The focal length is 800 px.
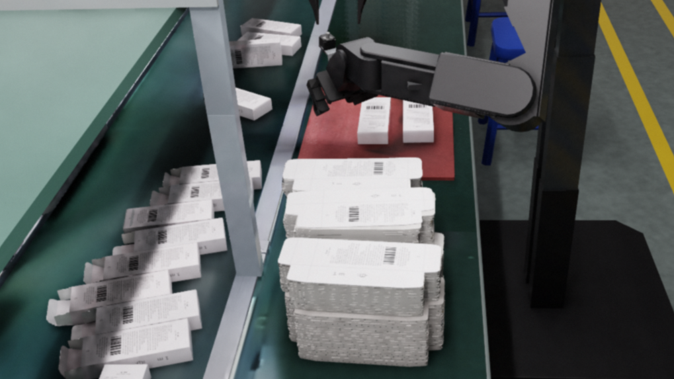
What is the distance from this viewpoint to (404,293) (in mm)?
1064

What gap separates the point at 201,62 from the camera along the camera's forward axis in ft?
3.61

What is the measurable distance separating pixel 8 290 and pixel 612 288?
142.6 cm

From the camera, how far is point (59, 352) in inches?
47.23

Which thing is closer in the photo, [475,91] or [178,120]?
[475,91]

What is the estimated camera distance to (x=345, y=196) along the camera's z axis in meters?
1.24

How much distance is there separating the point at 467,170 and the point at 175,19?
719 millimetres

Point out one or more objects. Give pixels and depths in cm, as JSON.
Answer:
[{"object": "flat white carton", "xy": [400, 269], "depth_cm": 108.9}, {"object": "white box", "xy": [87, 349], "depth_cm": 115.9}]

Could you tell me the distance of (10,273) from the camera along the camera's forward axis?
4.484 feet

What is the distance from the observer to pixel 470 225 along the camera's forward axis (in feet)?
4.59

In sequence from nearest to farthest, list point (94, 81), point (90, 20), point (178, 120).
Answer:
1. point (94, 81)
2. point (90, 20)
3. point (178, 120)

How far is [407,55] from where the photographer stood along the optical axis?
1.34 meters

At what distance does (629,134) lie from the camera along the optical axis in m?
3.11

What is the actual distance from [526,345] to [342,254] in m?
0.91

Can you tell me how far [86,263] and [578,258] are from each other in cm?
132.5

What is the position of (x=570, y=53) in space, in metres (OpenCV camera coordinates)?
(0.470, -0.274, 1.600)

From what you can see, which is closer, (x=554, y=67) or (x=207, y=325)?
(x=207, y=325)

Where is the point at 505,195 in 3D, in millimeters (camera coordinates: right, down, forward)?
(596, 21, 2808)
